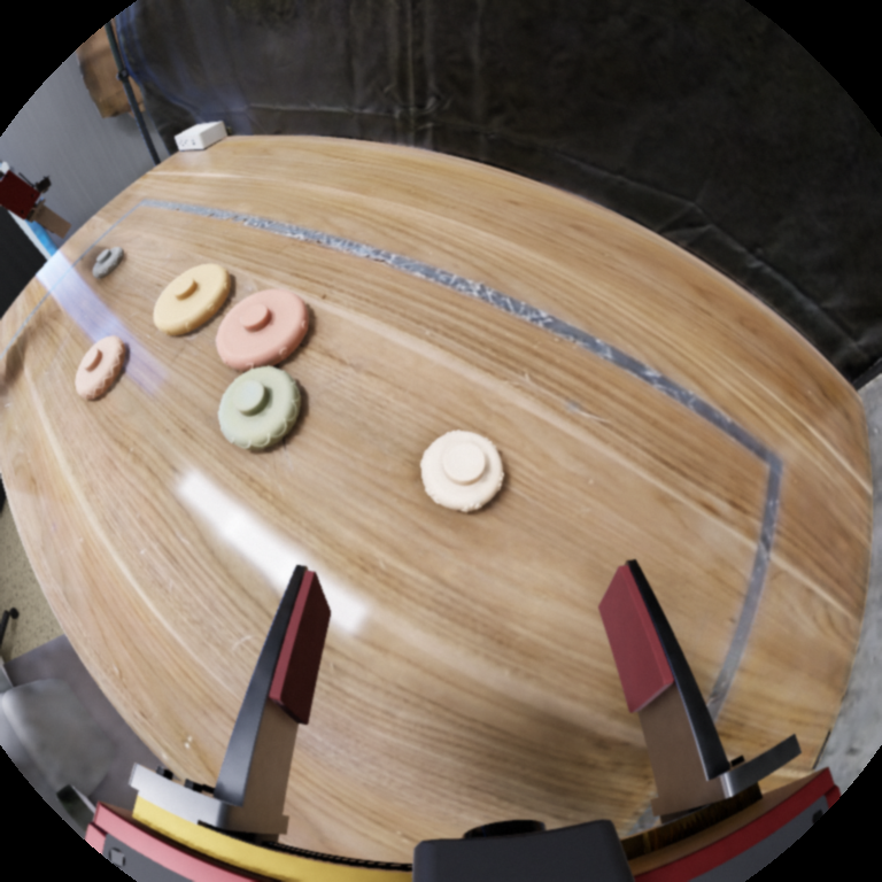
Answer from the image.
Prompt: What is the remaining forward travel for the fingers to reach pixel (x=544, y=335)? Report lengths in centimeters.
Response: About 22.6 centimeters along the axis.

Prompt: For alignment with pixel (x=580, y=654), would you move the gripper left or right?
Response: Right for pixel (x=580, y=654).

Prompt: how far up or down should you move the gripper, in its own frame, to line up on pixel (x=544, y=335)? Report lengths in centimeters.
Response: Move 2.1 centimeters up.

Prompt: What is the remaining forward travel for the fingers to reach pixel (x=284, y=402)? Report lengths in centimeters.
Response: Pixel (x=284, y=402): 15.4 centimeters.

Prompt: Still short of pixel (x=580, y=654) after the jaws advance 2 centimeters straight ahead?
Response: yes

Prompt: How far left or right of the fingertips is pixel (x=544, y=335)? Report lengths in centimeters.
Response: Roughly 7.7 centimeters to the right.

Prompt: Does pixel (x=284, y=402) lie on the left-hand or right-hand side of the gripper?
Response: Confirmed: left.

